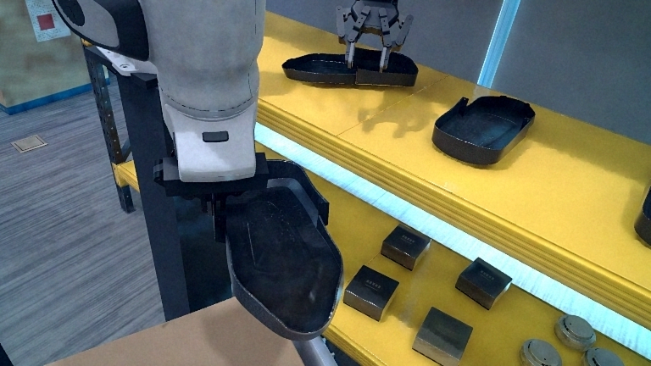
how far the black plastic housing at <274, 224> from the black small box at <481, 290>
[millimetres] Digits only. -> 821
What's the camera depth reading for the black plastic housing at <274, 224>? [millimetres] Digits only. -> 588
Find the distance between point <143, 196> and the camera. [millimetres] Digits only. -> 1013
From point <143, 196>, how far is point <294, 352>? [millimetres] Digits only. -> 564
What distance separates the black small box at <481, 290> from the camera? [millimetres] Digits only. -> 1197
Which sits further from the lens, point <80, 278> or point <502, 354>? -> point <80, 278>
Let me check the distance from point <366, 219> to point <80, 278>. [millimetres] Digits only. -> 969
